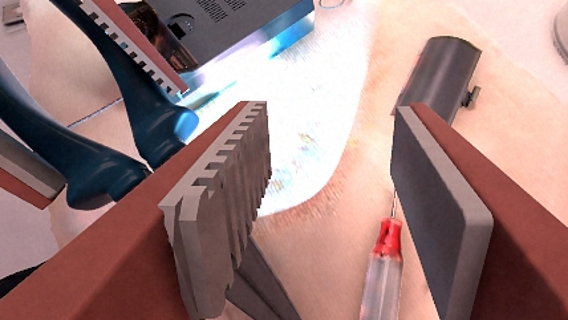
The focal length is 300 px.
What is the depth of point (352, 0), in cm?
23.8
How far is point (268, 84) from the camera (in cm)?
20.9
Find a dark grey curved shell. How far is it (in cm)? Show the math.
Position in the image: (438, 59)
Edges: (410, 69), (476, 98)
Span in pixels = sqrt((476 - 410)^2 + (98 - 69)^2) = 72 px
Physical span: about 4.7 cm
Depth = focal length * physical span / span in pixels = 300 * 4.7 / 72 = 19.6 cm
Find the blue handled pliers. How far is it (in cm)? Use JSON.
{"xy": [82, 171], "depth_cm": 10.4}
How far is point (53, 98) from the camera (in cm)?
20.9
